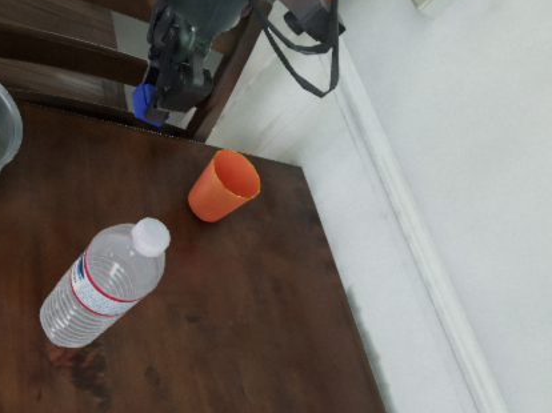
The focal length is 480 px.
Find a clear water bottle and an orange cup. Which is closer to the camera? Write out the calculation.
Clear water bottle: at (67, 317), depth ≈ 43.5 cm
Orange cup: at (230, 180), depth ≈ 69.0 cm
Depths: 43.5 < 69.0
Answer: clear water bottle
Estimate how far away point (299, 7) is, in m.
0.38
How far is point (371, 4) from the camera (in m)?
0.82
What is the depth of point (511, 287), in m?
0.60
